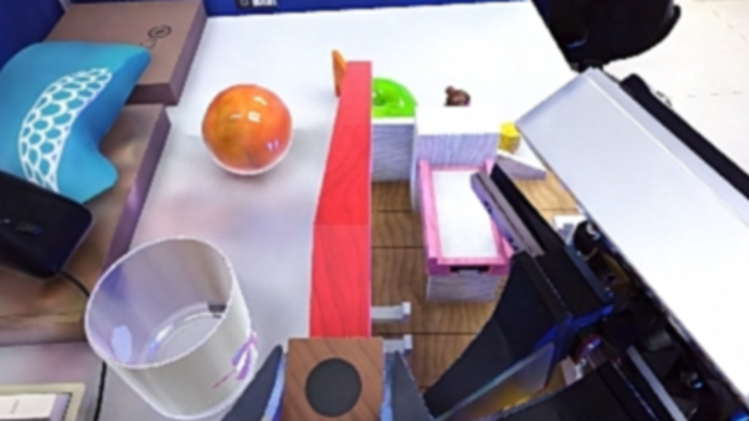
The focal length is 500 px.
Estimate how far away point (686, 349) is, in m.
0.14
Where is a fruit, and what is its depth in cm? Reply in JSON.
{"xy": [252, 141], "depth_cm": 40.5}
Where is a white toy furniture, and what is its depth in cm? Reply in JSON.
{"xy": [438, 141], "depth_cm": 30.3}
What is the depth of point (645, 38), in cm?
110.4
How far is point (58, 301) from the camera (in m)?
0.34
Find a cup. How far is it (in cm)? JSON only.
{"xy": [171, 303], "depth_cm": 33.8}
